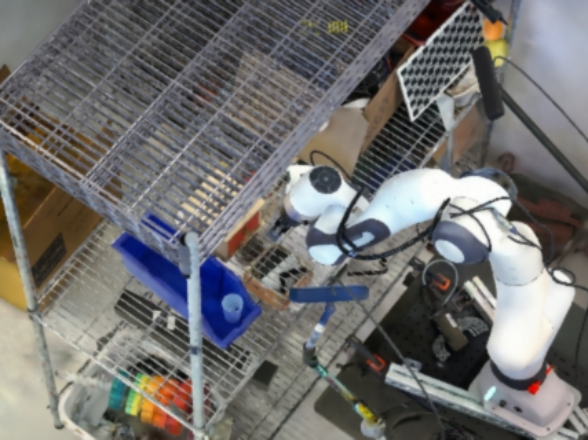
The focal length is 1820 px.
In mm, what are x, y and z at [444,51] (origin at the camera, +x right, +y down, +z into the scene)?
(377, -424, 4576)

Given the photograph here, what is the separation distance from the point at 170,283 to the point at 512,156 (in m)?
1.344

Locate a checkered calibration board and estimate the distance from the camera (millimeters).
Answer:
(439,47), 4553 millimeters

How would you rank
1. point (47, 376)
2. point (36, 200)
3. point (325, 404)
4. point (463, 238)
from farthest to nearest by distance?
point (36, 200), point (47, 376), point (325, 404), point (463, 238)

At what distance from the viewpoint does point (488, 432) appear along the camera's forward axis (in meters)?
4.193

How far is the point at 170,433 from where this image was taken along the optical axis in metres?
4.759

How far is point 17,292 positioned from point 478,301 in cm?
141.1

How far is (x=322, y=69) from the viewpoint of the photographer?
3.652 m

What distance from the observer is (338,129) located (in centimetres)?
447.7

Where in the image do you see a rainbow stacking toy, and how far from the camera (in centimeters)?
(117, 387), 464.9 centimeters

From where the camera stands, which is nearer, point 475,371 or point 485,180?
point 485,180

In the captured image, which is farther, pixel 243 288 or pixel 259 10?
pixel 243 288

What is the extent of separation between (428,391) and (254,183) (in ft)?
2.923

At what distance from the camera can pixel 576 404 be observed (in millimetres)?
4186

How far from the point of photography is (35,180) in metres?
5.057

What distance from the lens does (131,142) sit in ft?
11.799

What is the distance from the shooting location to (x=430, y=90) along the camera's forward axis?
4.615m

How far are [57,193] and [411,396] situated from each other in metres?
1.180

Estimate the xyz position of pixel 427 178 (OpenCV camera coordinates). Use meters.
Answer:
(0.272, -0.086, 3.709)
